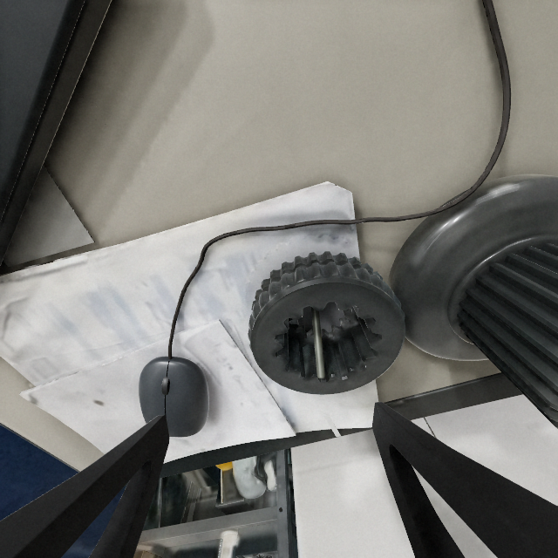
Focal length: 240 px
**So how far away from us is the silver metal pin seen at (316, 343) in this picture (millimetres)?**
160 mm.

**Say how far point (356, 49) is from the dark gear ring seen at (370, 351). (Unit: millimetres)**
163 mm.

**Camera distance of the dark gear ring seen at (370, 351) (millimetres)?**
156 mm.

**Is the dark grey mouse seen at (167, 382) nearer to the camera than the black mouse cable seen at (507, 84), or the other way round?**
The black mouse cable.

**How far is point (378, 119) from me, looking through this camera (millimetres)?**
130 mm.

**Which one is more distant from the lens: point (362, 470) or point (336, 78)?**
Point (362, 470).

